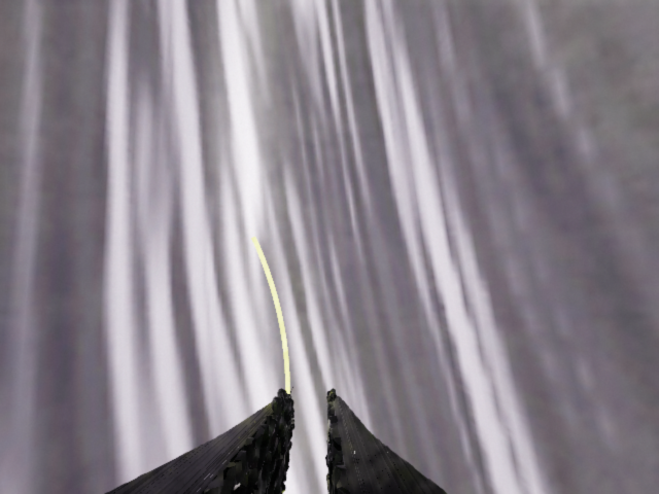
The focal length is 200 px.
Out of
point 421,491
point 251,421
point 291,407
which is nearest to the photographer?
point 421,491

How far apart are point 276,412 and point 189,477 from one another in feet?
0.098

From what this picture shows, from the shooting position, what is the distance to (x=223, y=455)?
0.111 feet

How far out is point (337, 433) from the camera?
4.3 centimetres

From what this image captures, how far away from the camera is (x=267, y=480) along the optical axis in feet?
0.146

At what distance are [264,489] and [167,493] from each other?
27 mm

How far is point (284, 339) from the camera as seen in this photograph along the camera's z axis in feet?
0.490

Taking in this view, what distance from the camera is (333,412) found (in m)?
0.055

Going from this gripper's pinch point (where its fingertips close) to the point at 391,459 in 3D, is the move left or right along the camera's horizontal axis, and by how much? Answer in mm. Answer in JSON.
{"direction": "right", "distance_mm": 17}

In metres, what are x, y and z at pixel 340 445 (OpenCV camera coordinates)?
(0.002, 0.038, 0.037)

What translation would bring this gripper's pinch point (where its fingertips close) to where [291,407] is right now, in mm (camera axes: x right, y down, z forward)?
(-6, -4, -2)

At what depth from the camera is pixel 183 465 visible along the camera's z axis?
0.101 feet

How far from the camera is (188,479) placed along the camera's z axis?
0.091 feet

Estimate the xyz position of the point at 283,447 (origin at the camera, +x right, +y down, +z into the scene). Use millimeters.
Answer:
(-14, 62, 61)

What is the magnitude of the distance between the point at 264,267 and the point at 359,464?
139 millimetres

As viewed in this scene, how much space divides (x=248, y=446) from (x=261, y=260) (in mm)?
129

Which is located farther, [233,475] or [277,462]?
[277,462]

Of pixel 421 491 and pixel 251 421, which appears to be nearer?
pixel 421 491

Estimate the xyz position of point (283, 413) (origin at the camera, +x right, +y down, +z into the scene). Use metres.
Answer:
(-0.014, 0.050, 0.060)

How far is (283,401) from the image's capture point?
0.061 metres

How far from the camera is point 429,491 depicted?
0.026 m

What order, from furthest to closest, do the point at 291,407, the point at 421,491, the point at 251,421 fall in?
the point at 291,407 → the point at 251,421 → the point at 421,491

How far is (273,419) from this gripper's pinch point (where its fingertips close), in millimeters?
28

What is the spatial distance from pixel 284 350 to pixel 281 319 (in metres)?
0.022

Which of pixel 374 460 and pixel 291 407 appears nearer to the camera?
pixel 374 460
